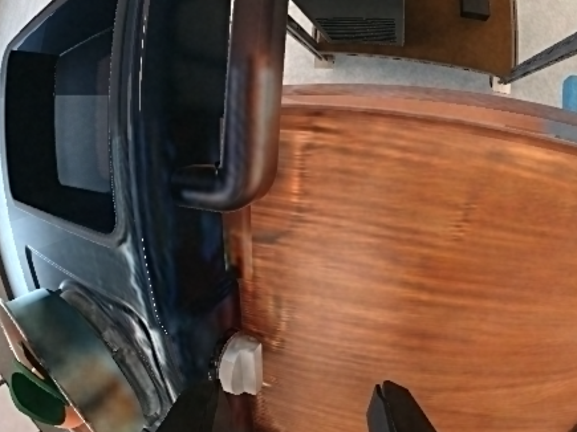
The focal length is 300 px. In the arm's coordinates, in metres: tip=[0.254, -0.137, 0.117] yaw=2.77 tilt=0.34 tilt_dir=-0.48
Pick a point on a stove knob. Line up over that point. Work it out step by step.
Stove knob: pixel (244, 350)
Where the gripper would land: (324, 346)
Gap right in the picture ~ -0.028 m
Gap up in the picture ~ 0.006 m
Picture right, in the arm's axes = (cos(yaw), sin(yaw)) = (cos(2.77), sin(2.77)) = (-0.932, 0.363)
Picture up, in the arm's axes = (-sin(yaw), cos(yaw)) = (-0.363, -0.932)
Move = gap right * picture right + gap up * picture up = -0.028 * (-0.932, 0.363) + 0.006 * (-0.363, -0.932) = (0.024, -0.016) m
New position = tip + move = (0.254, -0.137) + (0.024, -0.016) = (0.278, -0.153) m
Distance to move = sqrt(0.024**2 + (-0.016)**2) = 0.029 m
Lined up before moving (within 0.02 m)? 0.029 >= 0.02, so no
